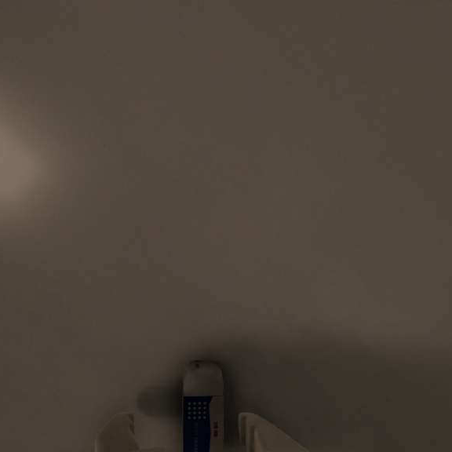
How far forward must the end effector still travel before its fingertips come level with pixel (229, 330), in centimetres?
1.1 centimetres
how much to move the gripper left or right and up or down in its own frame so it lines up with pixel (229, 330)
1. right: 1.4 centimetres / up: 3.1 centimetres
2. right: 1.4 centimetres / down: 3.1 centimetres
1. right: 1.4 centimetres / up: 3.1 centimetres
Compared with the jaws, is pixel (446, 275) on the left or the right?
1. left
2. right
2. right
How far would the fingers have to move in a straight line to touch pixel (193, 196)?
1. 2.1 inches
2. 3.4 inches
2. 3.4 inches
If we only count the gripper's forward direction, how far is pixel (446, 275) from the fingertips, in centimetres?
1.1 centimetres
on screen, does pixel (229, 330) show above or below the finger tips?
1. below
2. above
2. above
